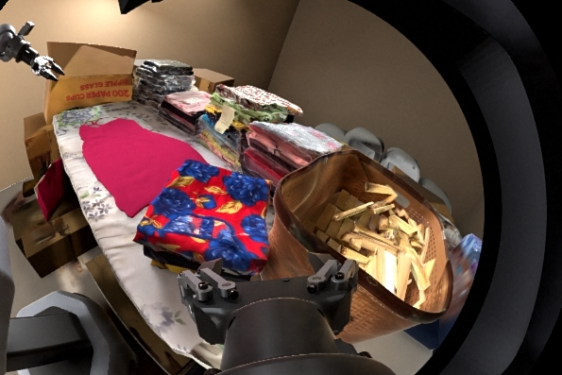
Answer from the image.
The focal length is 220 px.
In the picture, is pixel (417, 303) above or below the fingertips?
below

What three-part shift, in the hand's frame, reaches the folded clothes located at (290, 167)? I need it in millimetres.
right: 84 millimeters, up: 132 millimeters, forward: 358 millimeters

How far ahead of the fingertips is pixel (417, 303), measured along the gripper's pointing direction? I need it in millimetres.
106 millimeters

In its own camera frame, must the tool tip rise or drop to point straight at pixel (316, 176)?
up

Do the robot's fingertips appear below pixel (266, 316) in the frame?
no

